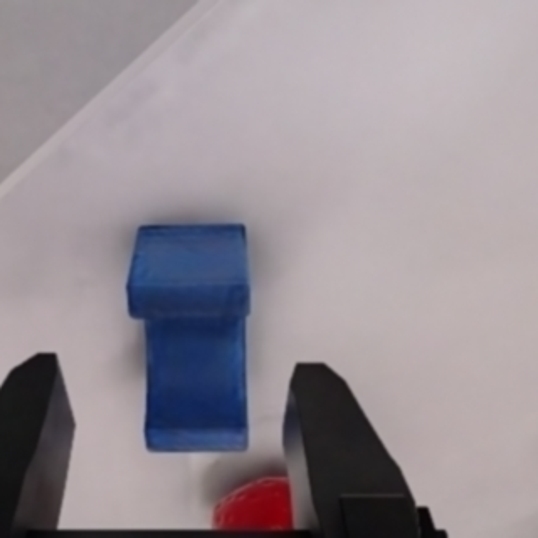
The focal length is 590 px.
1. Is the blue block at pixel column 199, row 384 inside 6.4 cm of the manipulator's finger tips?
Yes
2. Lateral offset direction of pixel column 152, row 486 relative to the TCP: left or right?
Left
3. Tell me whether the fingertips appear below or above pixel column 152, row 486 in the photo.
Above
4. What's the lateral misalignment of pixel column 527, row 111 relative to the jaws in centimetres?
8.6 cm right
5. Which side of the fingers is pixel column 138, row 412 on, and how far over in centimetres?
1.7 cm left
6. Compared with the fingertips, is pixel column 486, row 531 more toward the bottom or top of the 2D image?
Bottom
